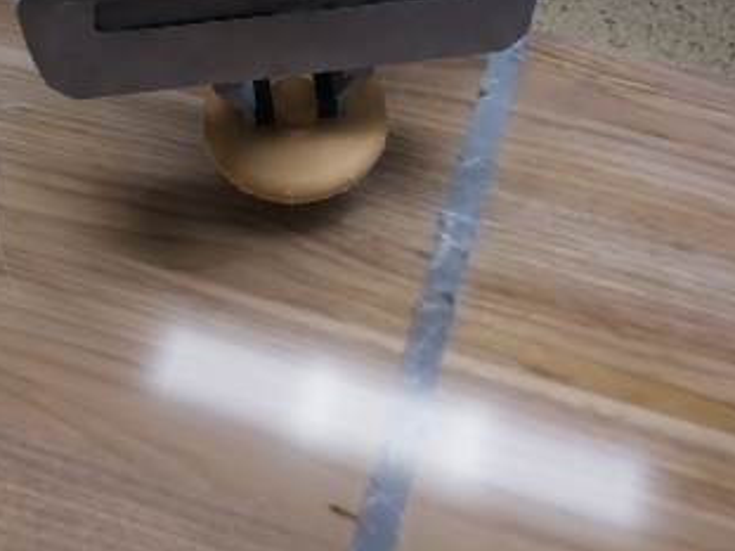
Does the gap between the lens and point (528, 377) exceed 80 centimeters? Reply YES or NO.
NO

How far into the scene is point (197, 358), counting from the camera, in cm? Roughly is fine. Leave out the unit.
34

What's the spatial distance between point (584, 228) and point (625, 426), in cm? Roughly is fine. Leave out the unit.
10

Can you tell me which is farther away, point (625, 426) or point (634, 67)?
point (634, 67)

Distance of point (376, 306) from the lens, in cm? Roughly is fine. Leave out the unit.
36

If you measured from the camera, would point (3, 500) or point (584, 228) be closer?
point (3, 500)

